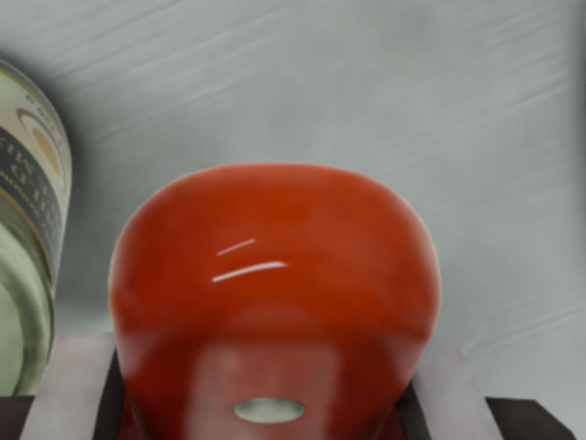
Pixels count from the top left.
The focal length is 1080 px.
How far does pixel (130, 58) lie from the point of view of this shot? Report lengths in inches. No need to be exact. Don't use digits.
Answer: twelve inches
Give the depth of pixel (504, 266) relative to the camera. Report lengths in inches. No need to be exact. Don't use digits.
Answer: thirteen inches
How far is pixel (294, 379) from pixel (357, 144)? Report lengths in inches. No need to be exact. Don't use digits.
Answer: ten inches
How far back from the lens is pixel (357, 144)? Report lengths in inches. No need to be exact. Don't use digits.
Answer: twelve inches
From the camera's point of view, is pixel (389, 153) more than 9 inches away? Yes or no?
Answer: yes
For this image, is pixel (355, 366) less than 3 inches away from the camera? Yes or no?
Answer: yes
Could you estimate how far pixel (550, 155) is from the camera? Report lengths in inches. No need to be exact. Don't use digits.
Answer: thirteen inches
